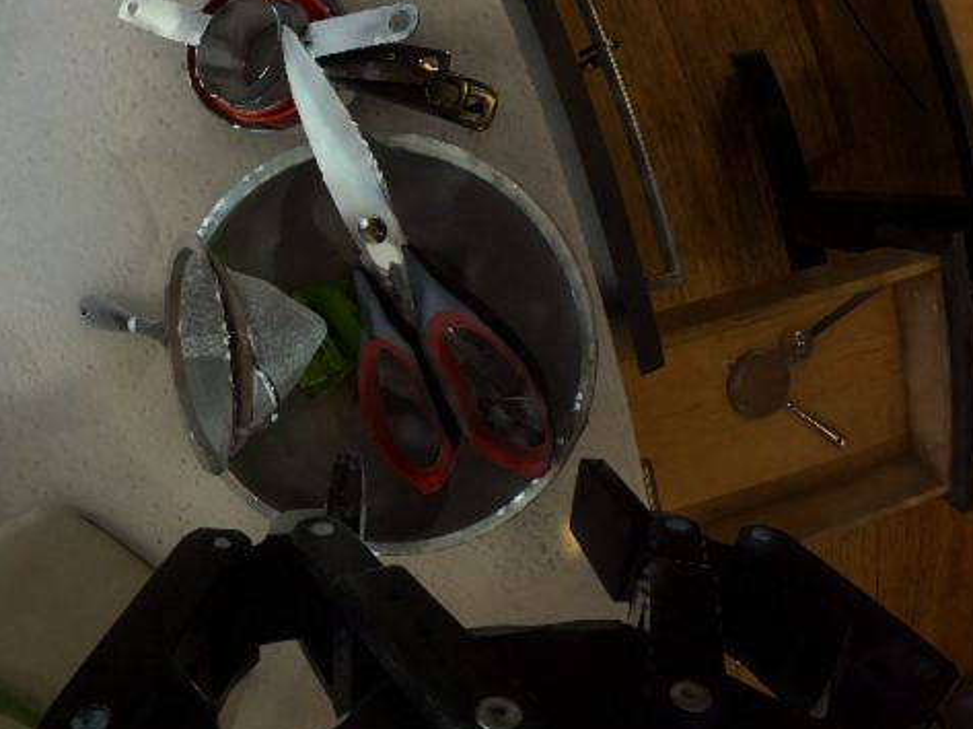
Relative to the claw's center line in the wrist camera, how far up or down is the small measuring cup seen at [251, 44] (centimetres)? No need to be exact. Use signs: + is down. -16
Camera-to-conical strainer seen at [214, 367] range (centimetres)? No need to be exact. 30
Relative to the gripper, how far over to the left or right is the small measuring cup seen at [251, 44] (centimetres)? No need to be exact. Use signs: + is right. -8
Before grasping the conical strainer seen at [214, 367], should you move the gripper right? No
